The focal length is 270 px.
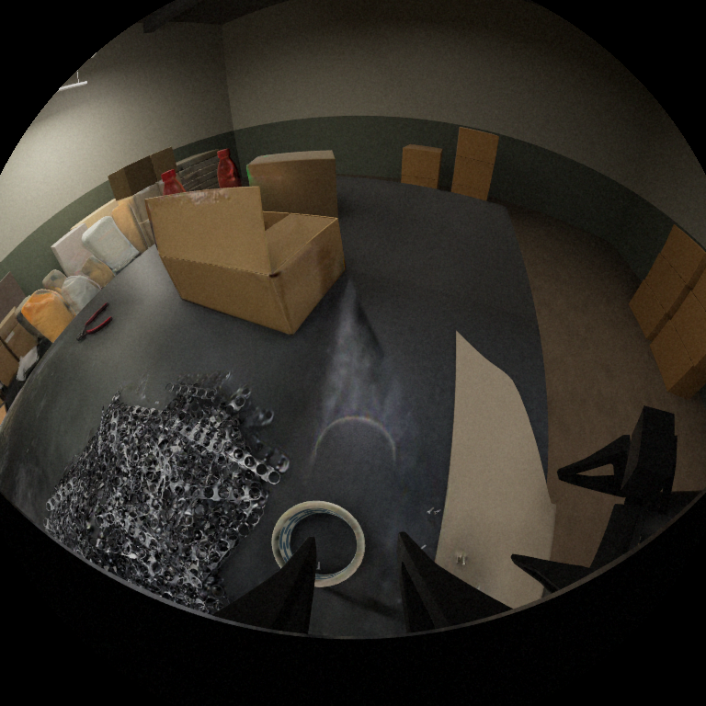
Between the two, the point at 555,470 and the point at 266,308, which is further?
the point at 555,470

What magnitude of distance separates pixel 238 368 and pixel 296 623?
40.1cm

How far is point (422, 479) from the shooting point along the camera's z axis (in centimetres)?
30.8

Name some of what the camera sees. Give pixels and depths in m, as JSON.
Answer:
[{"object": "brown cardboard box", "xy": [196, 240], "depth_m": 0.383}, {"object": "red bottle", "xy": [226, 176], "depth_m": 0.683}, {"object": "tape roll", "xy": [292, 513], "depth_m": 0.240}]

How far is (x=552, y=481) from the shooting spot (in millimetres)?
1052

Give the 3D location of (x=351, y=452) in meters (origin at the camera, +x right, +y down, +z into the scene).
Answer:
(-0.002, 0.128, 0.334)

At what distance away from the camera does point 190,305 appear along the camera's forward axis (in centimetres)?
53.8

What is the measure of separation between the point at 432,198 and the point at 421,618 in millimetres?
1196

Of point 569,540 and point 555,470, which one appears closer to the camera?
point 569,540

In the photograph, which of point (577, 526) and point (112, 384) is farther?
point (577, 526)

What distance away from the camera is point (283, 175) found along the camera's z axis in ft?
2.29

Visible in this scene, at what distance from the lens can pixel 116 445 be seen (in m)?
0.29

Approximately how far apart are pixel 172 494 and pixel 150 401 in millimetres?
194

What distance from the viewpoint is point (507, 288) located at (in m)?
0.56

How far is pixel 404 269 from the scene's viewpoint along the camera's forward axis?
0.60 meters

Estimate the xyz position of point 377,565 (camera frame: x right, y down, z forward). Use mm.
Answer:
(27, 240, 241)

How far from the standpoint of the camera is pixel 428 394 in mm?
387

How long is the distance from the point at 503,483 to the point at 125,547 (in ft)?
1.59
